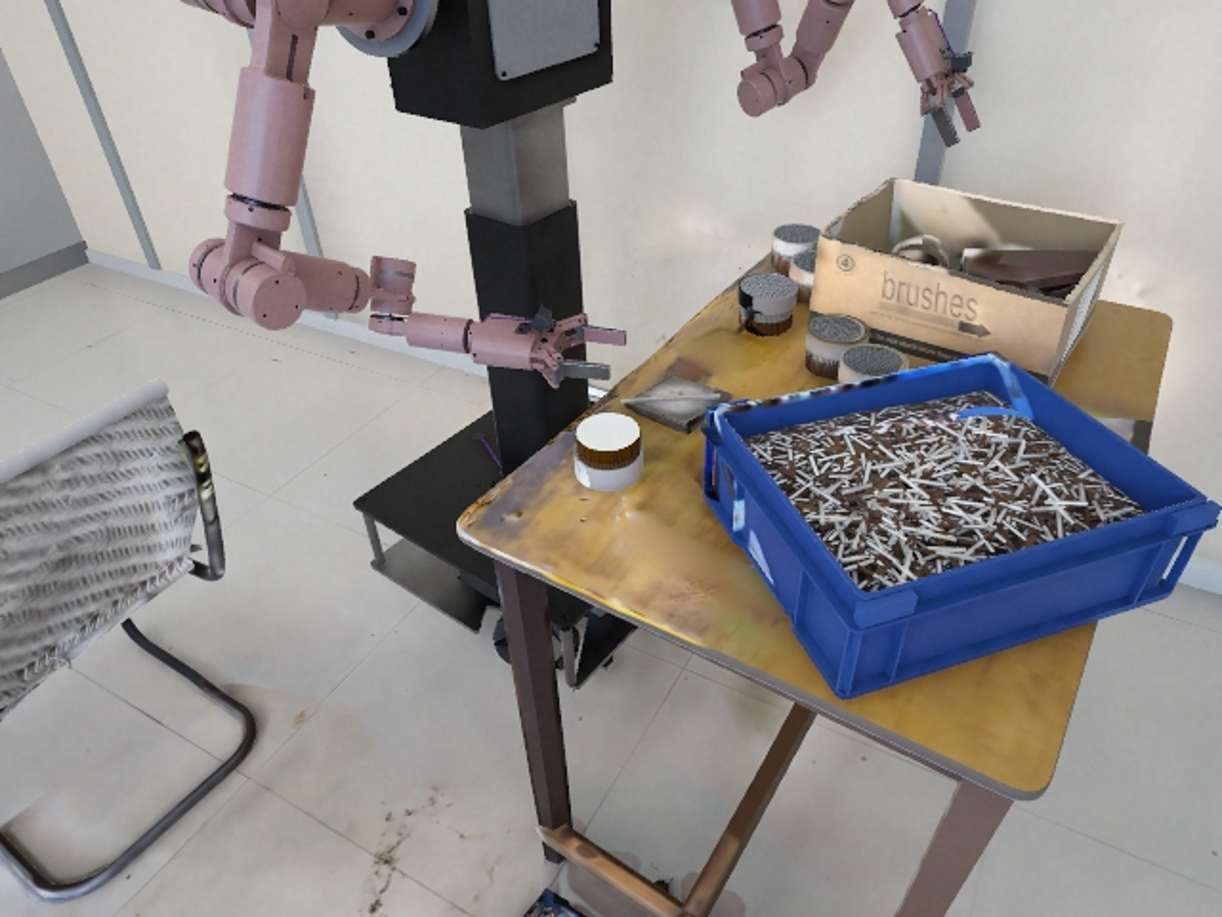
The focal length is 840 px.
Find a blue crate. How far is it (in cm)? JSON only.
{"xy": [1089, 572], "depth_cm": 75.0}
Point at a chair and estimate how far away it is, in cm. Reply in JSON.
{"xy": [73, 551], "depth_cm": 115.5}
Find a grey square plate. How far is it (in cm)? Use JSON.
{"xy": [663, 415], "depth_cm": 109.0}
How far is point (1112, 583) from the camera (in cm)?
77.5
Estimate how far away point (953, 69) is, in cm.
126.9
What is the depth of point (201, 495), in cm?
126.5
